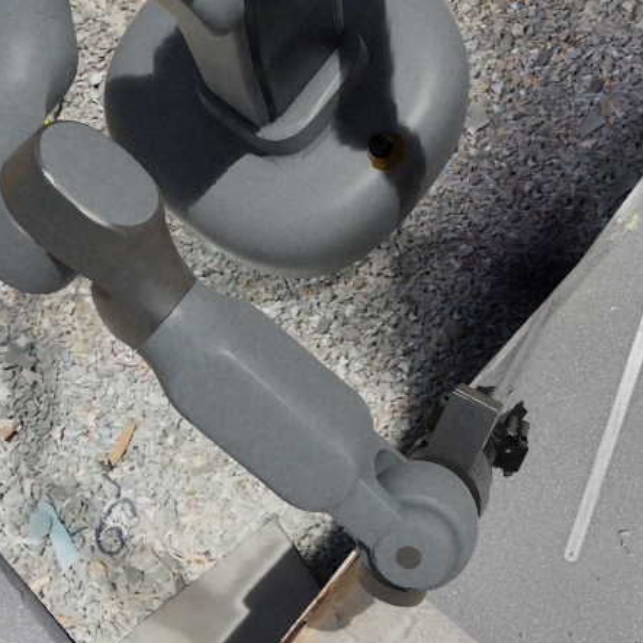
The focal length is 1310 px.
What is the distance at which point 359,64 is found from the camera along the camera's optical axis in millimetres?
2053

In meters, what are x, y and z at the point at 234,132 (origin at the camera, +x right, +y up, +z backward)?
(-0.140, 0.304, -2.109)

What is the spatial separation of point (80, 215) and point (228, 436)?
188mm

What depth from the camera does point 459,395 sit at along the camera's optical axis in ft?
3.32

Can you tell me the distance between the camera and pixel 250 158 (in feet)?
6.91

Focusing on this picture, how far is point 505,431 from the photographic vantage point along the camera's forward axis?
1149 mm

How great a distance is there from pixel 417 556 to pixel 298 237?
3.901 feet

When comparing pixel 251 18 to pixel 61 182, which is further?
pixel 251 18

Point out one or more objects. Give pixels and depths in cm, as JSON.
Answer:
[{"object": "long flat whitish strip", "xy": [608, 431], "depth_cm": 126.5}]

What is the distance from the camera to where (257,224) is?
209.5 cm

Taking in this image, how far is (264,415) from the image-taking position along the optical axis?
923mm

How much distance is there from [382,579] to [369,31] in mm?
1316

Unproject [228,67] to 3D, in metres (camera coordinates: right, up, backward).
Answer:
(-0.126, 0.345, -1.780)

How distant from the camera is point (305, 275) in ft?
7.31

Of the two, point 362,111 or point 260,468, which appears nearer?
point 260,468

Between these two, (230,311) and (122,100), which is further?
(122,100)

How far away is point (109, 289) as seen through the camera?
2.988ft

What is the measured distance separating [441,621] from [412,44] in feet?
3.69
